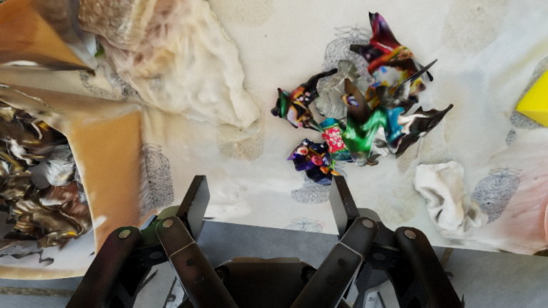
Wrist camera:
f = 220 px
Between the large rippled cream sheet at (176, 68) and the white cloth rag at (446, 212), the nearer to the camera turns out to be the large rippled cream sheet.
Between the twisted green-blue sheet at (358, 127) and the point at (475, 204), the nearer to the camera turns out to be the twisted green-blue sheet at (358, 127).
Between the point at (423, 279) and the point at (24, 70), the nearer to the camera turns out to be the point at (423, 279).
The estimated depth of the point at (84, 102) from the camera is 30.4 centimetres.
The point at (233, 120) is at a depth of 35.2 centimetres.
